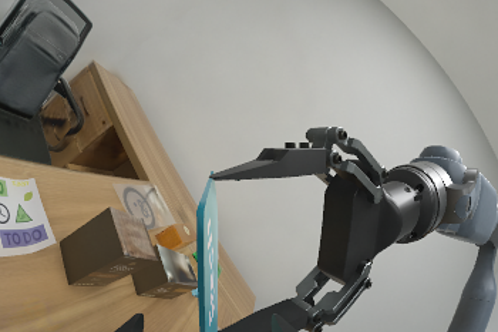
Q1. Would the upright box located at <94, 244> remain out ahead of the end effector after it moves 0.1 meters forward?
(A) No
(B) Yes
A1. (B)

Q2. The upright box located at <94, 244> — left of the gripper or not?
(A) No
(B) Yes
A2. (B)

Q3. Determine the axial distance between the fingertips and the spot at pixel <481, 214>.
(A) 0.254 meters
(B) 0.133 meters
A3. (B)

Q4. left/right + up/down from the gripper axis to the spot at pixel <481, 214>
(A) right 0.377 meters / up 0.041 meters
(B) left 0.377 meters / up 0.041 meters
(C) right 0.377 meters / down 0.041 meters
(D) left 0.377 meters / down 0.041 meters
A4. (C)

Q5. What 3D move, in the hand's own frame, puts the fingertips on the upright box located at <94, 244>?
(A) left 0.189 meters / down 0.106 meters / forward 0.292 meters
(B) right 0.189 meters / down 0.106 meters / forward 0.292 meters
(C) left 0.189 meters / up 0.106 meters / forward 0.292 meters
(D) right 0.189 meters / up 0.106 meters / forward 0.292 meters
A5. (A)

